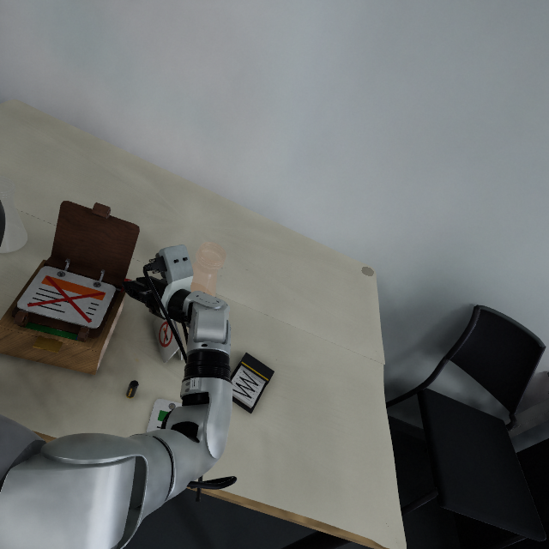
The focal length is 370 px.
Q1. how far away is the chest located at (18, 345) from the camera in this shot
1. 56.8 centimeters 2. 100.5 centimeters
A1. 1.

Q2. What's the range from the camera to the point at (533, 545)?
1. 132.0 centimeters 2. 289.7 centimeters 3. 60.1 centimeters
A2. 1.

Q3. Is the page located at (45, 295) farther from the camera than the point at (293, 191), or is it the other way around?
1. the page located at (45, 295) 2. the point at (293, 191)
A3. 2.

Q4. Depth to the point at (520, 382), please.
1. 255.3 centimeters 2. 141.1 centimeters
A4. 2.

